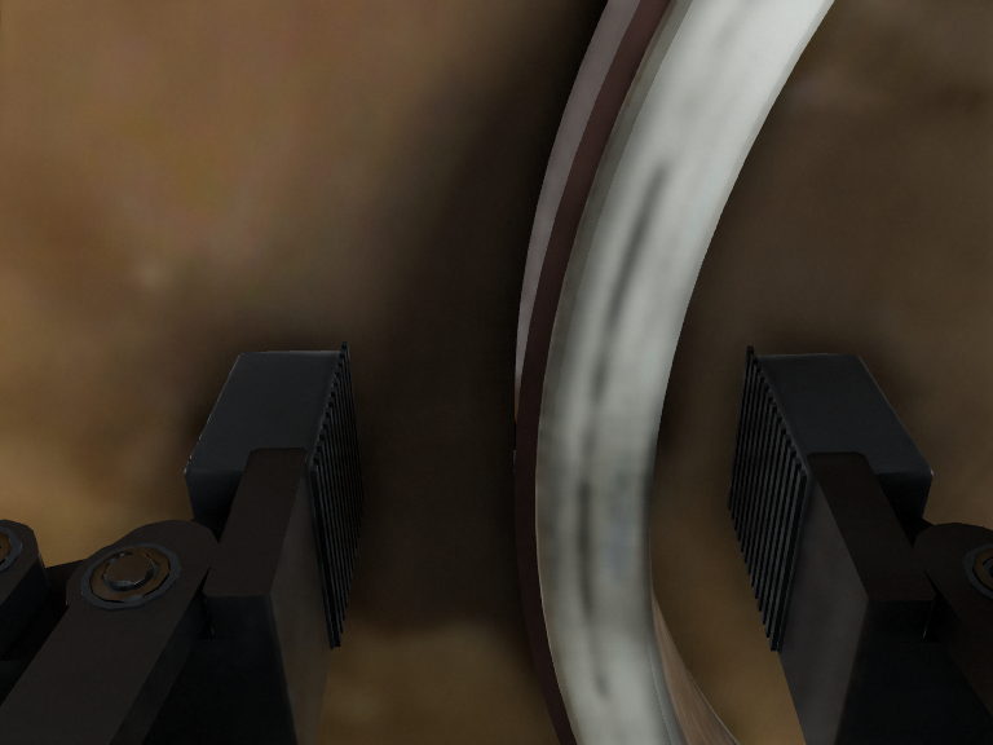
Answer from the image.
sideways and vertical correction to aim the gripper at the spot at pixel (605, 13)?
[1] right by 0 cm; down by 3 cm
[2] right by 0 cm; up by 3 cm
[2]
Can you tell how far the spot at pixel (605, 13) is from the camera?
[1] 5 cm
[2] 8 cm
[2]
